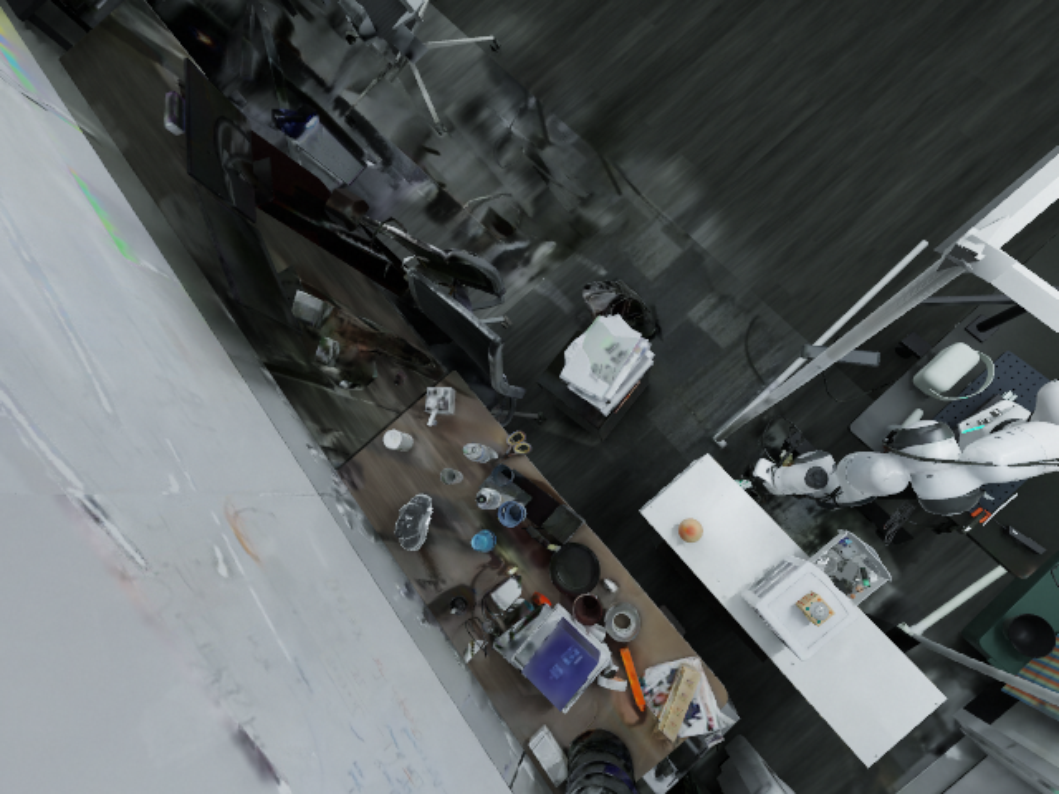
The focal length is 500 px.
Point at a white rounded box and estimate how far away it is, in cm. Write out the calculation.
Location: (963, 359)
Edge pixels: (934, 397), (980, 352)
Apparent span = sqrt((980 - 934)^2 + (397 - 352)^2) = 64 px
True span ≈ 19.5 cm
Distance from the camera = focal length * true span / apparent span = 500 * 19.5 / 64 = 152.3 cm
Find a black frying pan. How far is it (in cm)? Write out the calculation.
Location: (570, 571)
Edge pixels: (549, 564), (586, 545)
Apparent span = sqrt((586 - 549)^2 + (564 - 545)^2) = 42 px
True span ≈ 14.1 cm
Distance from the camera = focal length * true span / apparent span = 500 * 14.1 / 42 = 167.9 cm
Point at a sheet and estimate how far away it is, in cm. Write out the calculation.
Location: (611, 358)
Edge pixels: (580, 386), (624, 321)
Apparent span = sqrt((624 - 580)^2 + (386 - 321)^2) = 78 px
True span ≈ 31.1 cm
Distance from the camera = focal length * true span / apparent span = 500 * 31.1 / 78 = 199.4 cm
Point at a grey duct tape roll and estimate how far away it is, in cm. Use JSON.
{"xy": [626, 609], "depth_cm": 161.4}
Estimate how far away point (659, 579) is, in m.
2.368
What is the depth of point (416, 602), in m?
1.767
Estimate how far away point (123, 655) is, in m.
0.827
